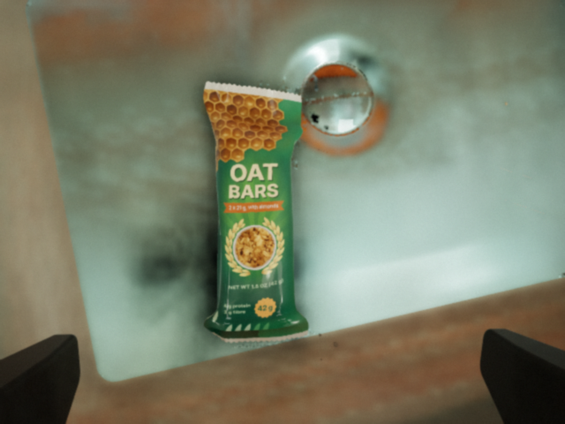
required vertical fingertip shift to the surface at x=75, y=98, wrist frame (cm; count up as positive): 5
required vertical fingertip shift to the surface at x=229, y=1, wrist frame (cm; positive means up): 10
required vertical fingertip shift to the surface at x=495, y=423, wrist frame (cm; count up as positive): -10
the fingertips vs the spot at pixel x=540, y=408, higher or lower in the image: higher
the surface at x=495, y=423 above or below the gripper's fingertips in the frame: below
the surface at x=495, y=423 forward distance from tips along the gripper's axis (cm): 11
